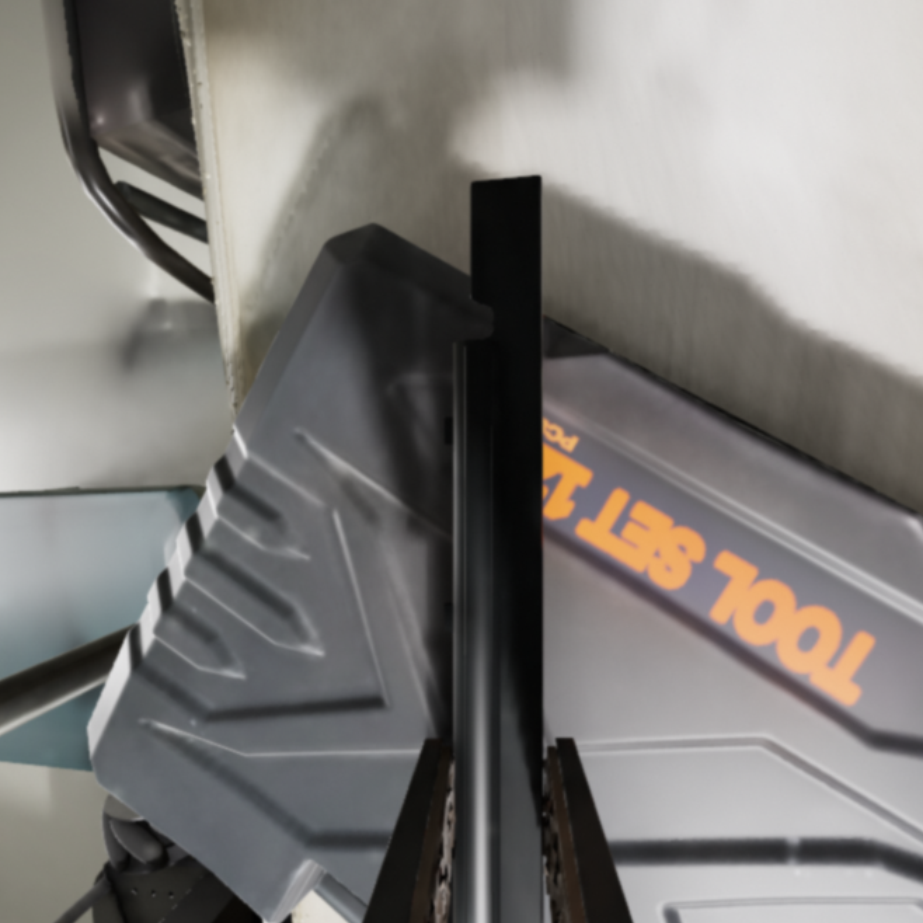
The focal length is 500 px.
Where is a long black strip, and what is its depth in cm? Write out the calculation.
Location: (490, 742)
Endpoints: (453, 568), (542, 568)
Size in pixels = 542 - 453 = 89 px
Actual size ≈ 1.9 cm
Distance from the camera = focal length × actual size / size in pixels = 500 × 1.9 / 89 = 10.7 cm
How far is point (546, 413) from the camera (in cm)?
15.5
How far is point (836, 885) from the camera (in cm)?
13.6
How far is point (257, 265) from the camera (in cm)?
26.3
